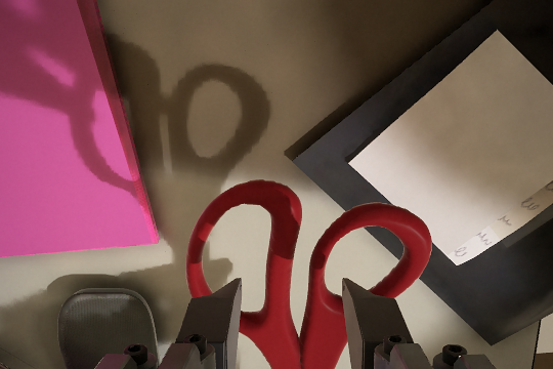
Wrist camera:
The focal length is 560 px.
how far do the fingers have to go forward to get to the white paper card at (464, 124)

0.066 meters

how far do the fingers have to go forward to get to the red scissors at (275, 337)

0.021 meters

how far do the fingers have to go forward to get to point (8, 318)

0.126 meters

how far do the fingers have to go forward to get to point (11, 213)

0.094 meters

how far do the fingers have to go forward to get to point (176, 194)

0.096 meters

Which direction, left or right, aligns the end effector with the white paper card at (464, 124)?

right

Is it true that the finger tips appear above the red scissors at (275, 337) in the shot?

yes

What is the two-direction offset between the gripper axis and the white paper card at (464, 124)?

0.077 meters to the right, 0.049 meters up

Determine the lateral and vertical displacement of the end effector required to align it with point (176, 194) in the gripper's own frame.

0.060 meters to the left, 0.010 meters up

